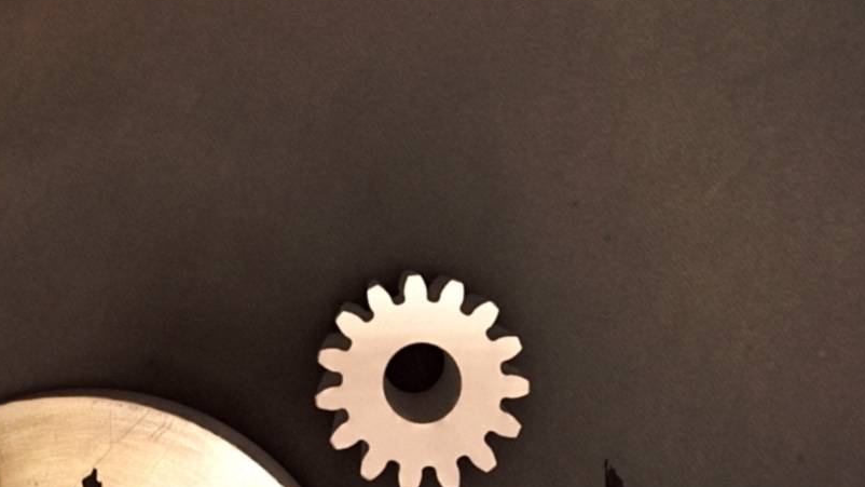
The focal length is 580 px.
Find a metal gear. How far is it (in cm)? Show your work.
Pixel: (361, 393)
Endpoints: (326, 338), (520, 431)
Size in pixels = √((520 − 326)² + (431 − 338)²) = 215 px
Actual size ≈ 4.3 cm
Distance from the camera = focal length × actual size / size in pixels = 580 × 4.3 / 215 = 11.6 cm
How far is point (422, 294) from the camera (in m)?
0.12
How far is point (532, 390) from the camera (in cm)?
13.8
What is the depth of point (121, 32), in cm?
14.9
